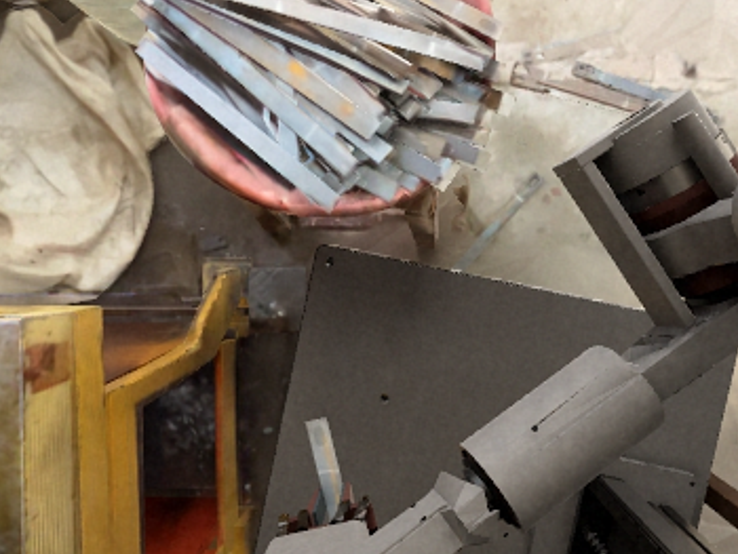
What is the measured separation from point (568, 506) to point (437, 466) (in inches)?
6.82

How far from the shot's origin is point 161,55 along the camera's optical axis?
651mm

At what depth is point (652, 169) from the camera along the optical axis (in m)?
0.332

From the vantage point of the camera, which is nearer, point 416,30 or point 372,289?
point 416,30

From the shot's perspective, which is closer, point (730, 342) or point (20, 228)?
point (730, 342)

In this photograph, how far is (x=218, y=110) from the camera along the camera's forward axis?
0.647m

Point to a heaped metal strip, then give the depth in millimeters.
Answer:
(384,150), 651 millimeters

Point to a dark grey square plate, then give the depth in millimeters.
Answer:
(283, 304), 1080 millimeters

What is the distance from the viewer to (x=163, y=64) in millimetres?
651

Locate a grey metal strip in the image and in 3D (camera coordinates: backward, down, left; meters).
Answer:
[327,453], at (-0.632, 0.178, 0.042)

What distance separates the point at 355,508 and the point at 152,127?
90.1 cm

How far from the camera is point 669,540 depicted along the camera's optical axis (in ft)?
2.026

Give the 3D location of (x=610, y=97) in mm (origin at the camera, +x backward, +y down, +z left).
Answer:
(-1182, -340, -456)

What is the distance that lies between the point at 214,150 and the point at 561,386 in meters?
0.479

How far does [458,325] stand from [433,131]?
282mm

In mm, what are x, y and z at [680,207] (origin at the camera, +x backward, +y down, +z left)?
(-333, -37, -164)

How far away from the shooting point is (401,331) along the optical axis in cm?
82.9

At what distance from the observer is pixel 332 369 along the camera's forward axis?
834 millimetres

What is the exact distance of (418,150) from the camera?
651mm

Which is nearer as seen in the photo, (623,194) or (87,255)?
(623,194)
